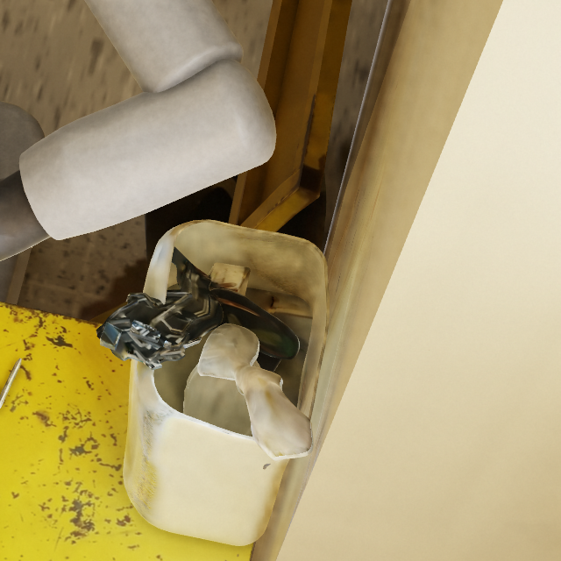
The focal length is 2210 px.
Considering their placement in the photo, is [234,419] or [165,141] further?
[234,419]

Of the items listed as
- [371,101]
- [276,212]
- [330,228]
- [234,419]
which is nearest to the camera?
[234,419]

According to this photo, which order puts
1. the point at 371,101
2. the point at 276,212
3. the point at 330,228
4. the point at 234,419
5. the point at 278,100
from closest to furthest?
the point at 234,419
the point at 276,212
the point at 278,100
the point at 371,101
the point at 330,228

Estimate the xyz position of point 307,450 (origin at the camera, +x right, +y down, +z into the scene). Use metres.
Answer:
(0.022, 0.141, 1.840)

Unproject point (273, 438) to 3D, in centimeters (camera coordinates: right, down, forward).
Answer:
(-0.6, 13.2, 184.1)

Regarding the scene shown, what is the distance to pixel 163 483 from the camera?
79.16 inches

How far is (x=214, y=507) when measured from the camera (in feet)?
6.69

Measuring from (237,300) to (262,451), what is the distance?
0.16 meters

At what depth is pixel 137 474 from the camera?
202.8 cm

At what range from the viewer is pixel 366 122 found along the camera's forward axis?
271.7cm

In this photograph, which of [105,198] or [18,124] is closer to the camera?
[105,198]

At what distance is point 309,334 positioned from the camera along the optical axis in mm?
2080

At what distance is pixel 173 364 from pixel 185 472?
0.11 metres

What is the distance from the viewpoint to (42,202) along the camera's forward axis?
170.7 cm

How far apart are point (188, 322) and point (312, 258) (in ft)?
0.47

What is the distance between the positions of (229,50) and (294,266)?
0.40m

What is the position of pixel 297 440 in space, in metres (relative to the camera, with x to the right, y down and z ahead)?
(0.014, 0.133, 1.841)

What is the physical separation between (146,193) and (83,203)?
0.163ft

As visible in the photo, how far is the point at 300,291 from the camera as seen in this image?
208.8 cm

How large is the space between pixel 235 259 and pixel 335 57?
1.468 feet

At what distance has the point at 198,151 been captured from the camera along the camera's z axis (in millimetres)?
1672

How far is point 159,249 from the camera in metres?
1.98

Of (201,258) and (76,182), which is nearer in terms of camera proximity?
(76,182)
